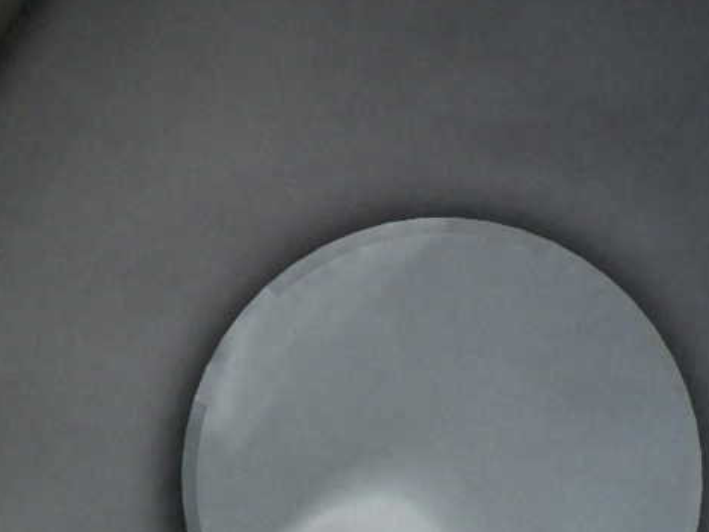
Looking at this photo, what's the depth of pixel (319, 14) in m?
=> 0.164 m
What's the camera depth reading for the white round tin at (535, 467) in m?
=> 0.148 m
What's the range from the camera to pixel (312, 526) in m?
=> 0.148 m
